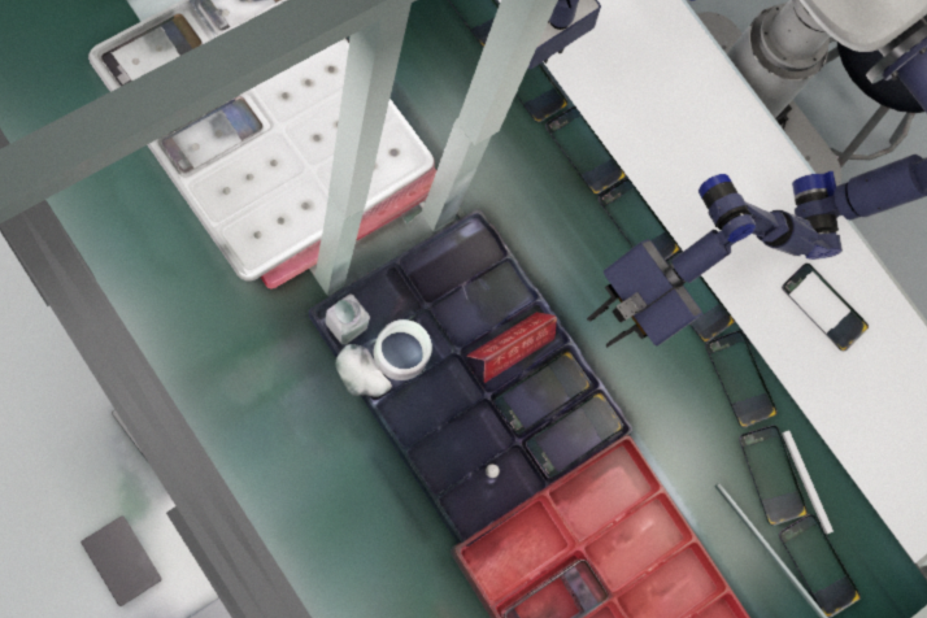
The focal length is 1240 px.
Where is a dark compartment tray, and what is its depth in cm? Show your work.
Pixel: (483, 281)
Opposite edges: (395, 257), (545, 486)
Apparent size = √((545 − 395)² + (486 − 257)²) = 274 px
True size ≈ 47.8 cm
Depth = focal length × true size ÷ apparent size = 1240 × 47.8 ÷ 274 = 216.3 cm
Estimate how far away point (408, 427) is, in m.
2.112
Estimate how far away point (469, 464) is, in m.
2.111
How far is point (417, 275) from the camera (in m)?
2.191
